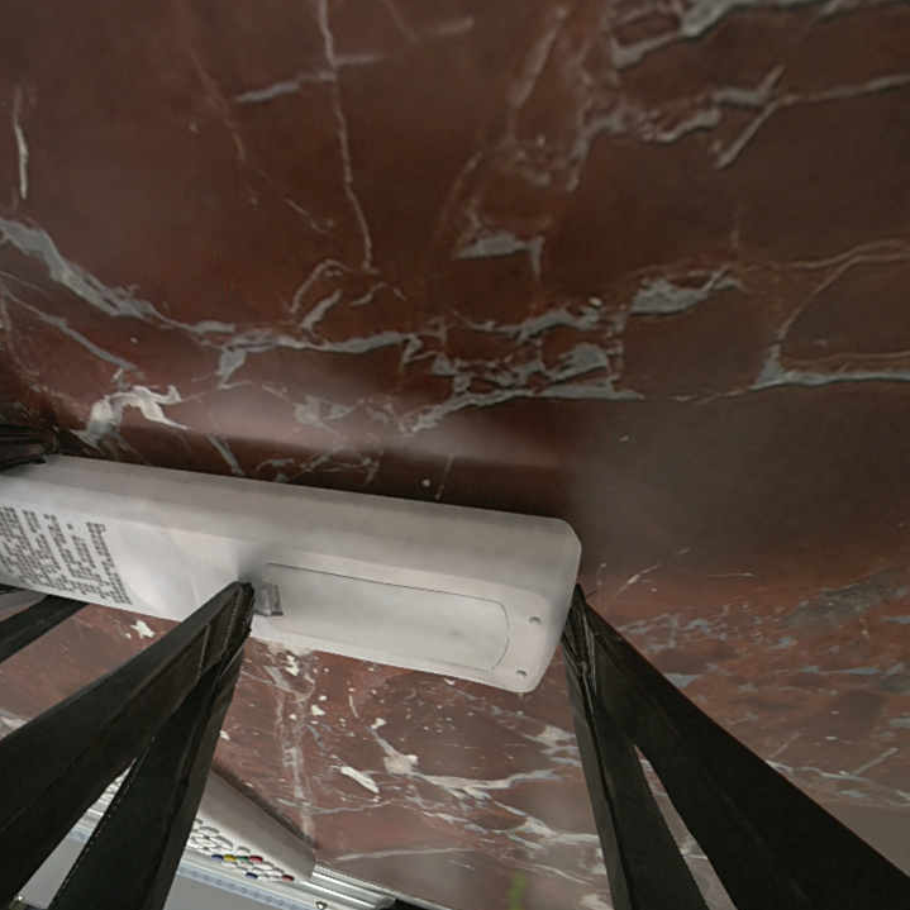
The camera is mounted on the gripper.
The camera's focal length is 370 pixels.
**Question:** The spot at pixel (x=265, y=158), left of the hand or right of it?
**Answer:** left

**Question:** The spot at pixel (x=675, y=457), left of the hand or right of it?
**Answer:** right

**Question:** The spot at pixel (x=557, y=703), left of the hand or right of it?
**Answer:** right

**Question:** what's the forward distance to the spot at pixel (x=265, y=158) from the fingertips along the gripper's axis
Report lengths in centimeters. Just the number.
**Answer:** 2.3

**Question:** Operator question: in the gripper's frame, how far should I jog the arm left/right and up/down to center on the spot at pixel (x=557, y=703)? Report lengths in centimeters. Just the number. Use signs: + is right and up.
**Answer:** (5.3, -6.6)

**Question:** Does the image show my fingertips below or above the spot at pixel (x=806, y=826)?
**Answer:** above

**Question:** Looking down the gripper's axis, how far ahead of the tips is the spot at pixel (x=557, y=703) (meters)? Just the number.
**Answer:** 0.013

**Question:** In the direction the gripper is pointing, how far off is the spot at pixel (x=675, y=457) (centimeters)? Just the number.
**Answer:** 1.2

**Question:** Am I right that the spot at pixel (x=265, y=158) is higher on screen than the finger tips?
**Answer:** yes

